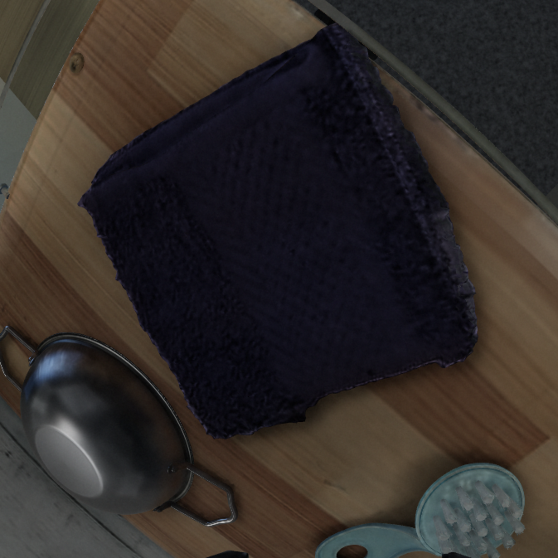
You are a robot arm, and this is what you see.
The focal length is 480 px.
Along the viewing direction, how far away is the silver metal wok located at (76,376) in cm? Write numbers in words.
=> eighteen centimetres
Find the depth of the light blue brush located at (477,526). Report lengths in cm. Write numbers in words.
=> fourteen centimetres
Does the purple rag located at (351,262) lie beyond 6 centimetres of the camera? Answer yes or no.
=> yes
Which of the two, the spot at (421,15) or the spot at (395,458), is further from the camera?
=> the spot at (421,15)
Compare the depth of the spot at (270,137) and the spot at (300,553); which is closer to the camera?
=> the spot at (270,137)
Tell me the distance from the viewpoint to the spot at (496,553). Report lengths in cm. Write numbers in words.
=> thirteen centimetres
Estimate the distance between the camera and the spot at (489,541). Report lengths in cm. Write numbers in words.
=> fourteen centimetres
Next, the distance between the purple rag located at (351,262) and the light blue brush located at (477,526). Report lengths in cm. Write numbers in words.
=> ten centimetres
